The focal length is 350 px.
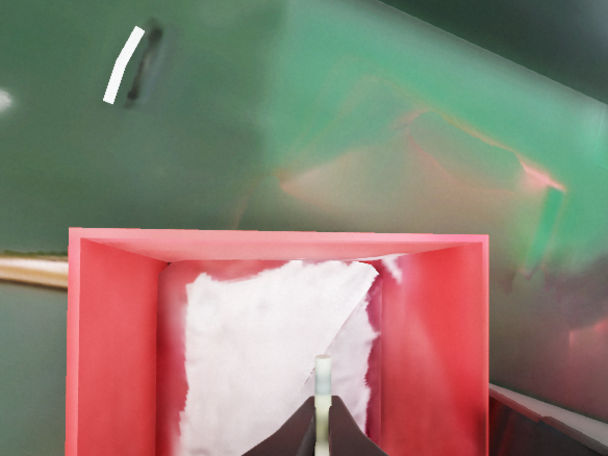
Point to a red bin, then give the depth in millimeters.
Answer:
(118, 387), 95 millimeters

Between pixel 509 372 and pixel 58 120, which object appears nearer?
pixel 58 120

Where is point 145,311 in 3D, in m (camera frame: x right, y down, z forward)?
(-0.049, 0.027, 0.117)

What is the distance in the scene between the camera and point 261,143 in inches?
6.12

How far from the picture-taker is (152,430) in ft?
0.406

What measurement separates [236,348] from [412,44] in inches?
6.29

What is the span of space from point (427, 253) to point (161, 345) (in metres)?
0.098

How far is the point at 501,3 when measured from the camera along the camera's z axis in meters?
0.186

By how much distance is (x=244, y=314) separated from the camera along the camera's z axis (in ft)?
0.427

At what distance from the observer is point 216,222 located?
15.0 centimetres

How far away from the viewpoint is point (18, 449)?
133mm

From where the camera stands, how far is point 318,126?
0.161 metres

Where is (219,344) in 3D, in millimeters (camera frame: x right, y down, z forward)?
(-29, 40, 125)

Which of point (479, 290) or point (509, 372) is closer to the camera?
point (479, 290)

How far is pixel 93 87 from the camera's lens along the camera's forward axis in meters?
0.144

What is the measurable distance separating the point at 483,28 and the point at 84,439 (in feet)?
0.756

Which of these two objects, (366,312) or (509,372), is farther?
(509,372)

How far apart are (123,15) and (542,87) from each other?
20.6 centimetres
